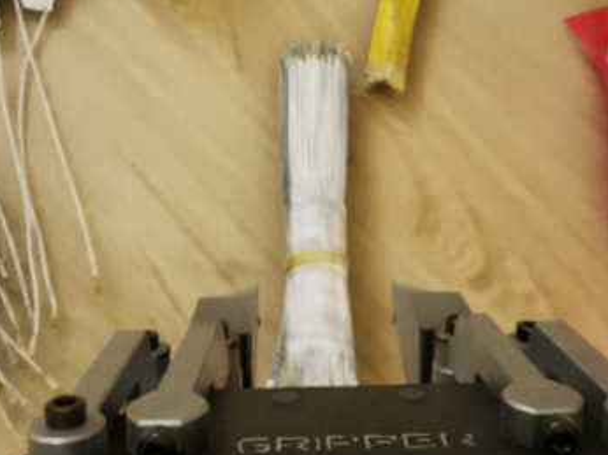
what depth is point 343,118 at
29cm
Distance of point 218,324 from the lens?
15cm
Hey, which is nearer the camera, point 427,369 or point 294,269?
Point 427,369
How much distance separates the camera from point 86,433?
11cm
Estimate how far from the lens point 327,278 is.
25cm
